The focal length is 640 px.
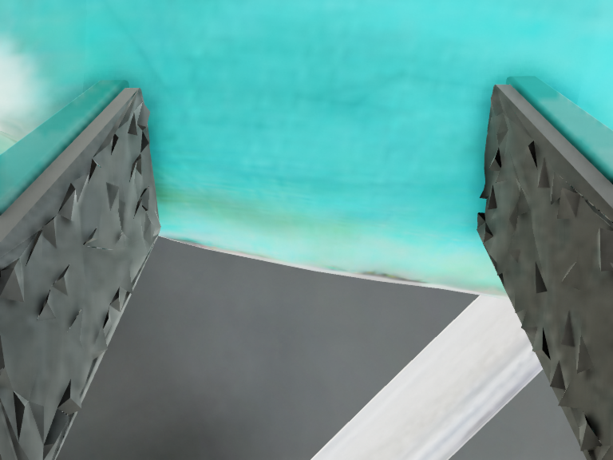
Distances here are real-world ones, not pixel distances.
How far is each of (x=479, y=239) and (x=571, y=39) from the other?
0.100 ft

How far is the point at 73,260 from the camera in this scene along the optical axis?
62mm

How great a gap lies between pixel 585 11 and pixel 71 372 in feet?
0.256

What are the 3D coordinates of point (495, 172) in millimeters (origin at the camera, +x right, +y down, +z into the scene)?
(25, -8, 86)

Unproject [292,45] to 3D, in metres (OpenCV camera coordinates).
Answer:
(-0.002, -0.025, 0.089)

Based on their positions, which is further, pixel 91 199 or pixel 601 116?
pixel 601 116

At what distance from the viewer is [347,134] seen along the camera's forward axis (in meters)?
0.091

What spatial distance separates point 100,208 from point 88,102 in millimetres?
17

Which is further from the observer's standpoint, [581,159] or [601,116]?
[601,116]

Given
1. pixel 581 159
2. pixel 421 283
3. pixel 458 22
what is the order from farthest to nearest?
pixel 421 283 > pixel 458 22 > pixel 581 159

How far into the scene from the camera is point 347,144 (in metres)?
0.091

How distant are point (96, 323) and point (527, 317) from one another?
47mm

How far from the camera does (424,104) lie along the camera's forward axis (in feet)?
0.300

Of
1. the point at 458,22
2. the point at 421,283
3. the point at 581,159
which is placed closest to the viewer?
the point at 581,159

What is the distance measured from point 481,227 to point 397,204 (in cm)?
1.2

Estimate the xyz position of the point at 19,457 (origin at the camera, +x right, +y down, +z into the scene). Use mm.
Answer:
(-23, 18, 51)

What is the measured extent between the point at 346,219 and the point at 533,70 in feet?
0.110

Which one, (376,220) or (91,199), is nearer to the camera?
(91,199)

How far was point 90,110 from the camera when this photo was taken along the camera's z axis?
7.5 centimetres

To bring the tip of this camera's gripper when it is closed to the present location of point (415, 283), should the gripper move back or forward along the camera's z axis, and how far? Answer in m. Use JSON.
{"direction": "forward", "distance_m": 0.019}

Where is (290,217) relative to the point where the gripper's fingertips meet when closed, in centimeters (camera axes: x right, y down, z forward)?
(-0.4, 0.8, 0.4)

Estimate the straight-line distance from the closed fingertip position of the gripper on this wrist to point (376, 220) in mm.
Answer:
12

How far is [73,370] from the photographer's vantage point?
0.062 m

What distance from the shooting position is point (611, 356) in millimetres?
52

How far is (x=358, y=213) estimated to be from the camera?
9.4cm

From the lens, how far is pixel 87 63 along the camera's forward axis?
91 millimetres

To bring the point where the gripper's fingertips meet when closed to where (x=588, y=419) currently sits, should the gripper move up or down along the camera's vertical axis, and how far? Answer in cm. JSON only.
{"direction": "down", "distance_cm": 2.7}
